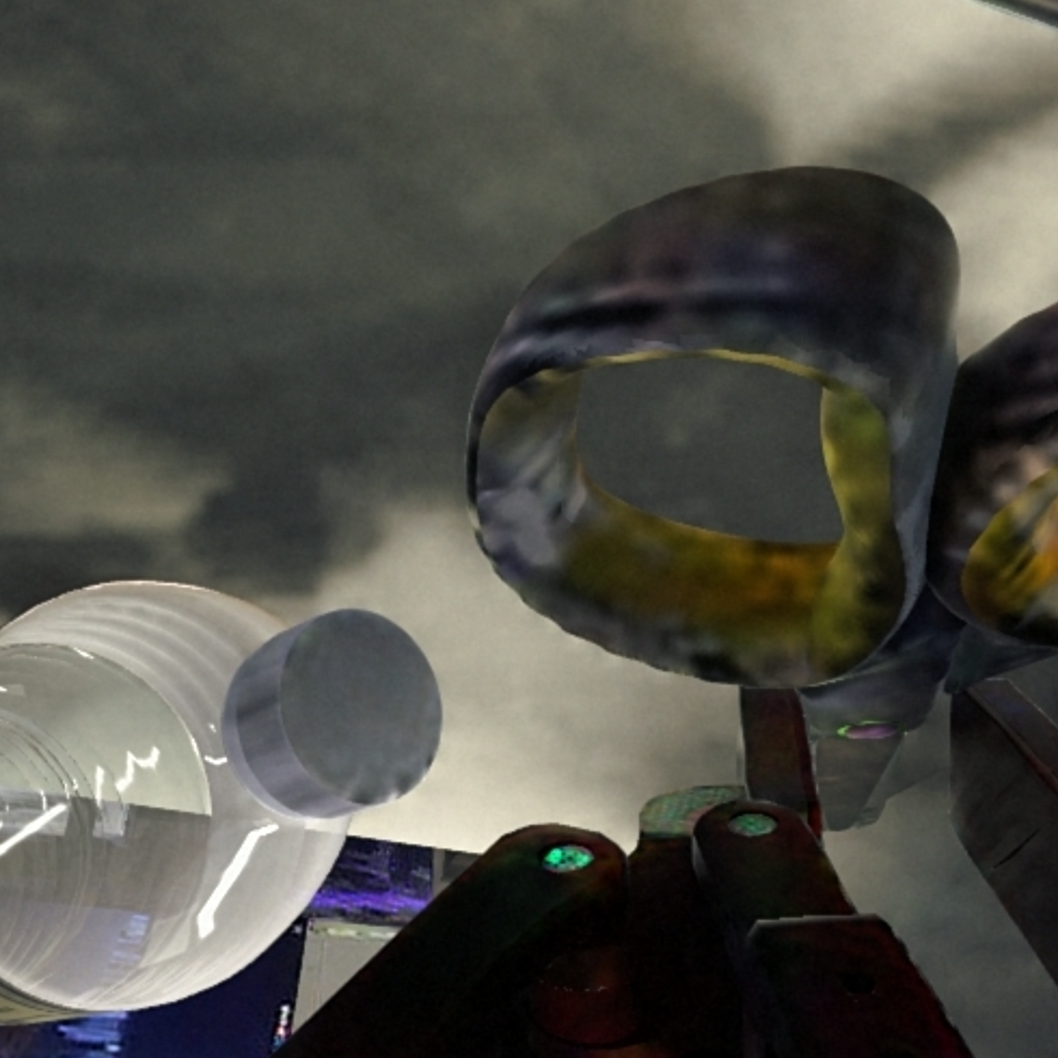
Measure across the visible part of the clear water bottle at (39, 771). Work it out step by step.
Actual size ≈ 6.0 cm
Endpoints: (18, 615), (73, 1016)
Size in the image = √((73 - 18)² + (1016 - 615)²) = 405 px
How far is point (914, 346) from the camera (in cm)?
8.5
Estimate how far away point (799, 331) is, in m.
0.08
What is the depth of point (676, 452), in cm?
16.8
